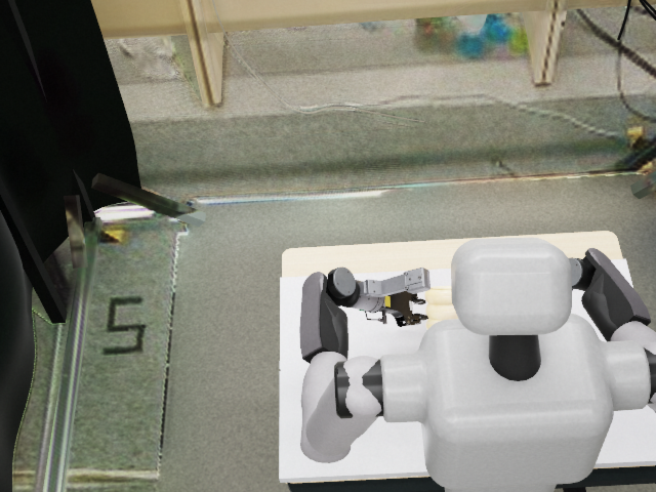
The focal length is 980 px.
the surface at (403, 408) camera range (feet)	4.6
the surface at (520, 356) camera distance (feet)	4.4
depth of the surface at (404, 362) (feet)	4.6
